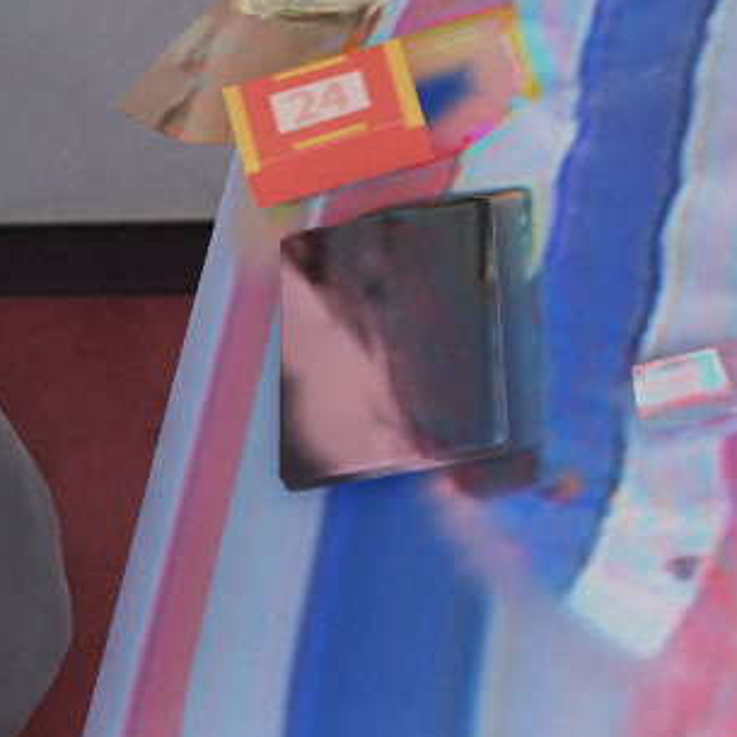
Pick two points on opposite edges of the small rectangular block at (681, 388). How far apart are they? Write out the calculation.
Actual size: about 4.0 cm
Edge pixels: (636, 399), (729, 377)
Apparent size = sqrt((729 - 636)^2 + (399 - 377)^2) = 96 px
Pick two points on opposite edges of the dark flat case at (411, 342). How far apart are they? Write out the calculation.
Actual size: about 10.1 cm
Edge pixels: (280, 351), (502, 336)
Apparent size = sqrt((502 - 280)^2 + (351 - 336)^2) = 223 px
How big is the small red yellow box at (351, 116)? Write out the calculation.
Actual size: about 8.8 cm
Edge pixels: (239, 148), (418, 97)
Apparent size = sqrt((418 - 239)^2 + (148 - 97)^2) = 186 px
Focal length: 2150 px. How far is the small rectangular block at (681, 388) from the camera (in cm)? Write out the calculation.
Distance from the camera = focal length * actual size / apparent size = 2150 * 4.0 / 96 = 89.6 cm
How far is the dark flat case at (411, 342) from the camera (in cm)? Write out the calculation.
Distance from the camera = focal length * actual size / apparent size = 2150 * 10.1 / 223 = 97.4 cm
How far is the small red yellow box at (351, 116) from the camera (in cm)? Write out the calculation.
Distance from the camera = focal length * actual size / apparent size = 2150 * 8.8 / 186 = 101.7 cm
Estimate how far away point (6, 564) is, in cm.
134.1
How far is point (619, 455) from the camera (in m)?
0.916
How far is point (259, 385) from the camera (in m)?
0.988
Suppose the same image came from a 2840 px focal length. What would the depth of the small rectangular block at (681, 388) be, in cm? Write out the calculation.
Distance from the camera = focal length * actual size / apparent size = 2840 * 4.0 / 96 = 118.3 cm
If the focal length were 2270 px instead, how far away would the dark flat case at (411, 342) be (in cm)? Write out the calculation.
Distance from the camera = focal length * actual size / apparent size = 2270 * 10.1 / 223 = 102.8 cm
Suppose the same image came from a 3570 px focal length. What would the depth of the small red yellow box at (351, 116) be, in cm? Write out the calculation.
Distance from the camera = focal length * actual size / apparent size = 3570 * 8.8 / 186 = 168.9 cm
